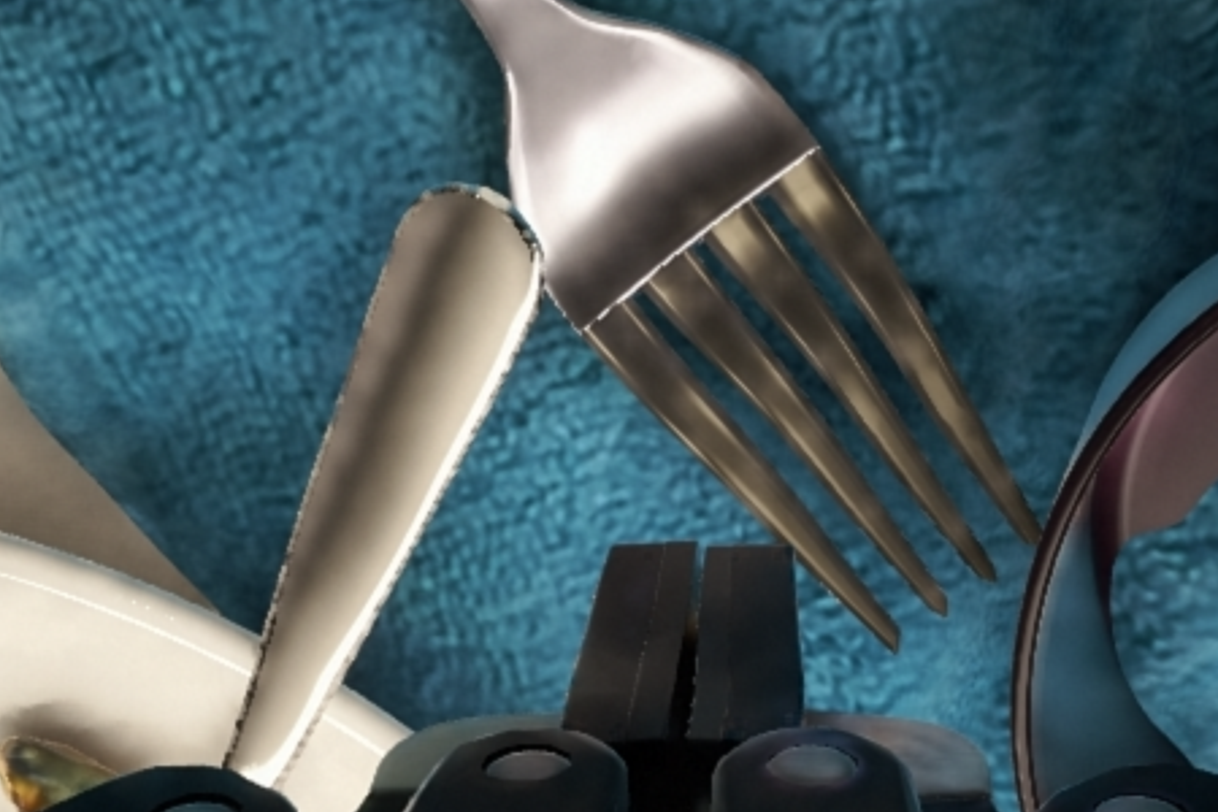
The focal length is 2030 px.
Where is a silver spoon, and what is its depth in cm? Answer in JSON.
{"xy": [445, 323], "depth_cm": 17.5}
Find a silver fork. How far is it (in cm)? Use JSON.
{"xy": [632, 198], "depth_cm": 19.6}
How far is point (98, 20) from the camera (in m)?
0.188
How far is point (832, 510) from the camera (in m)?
0.207
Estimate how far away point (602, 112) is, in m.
0.191
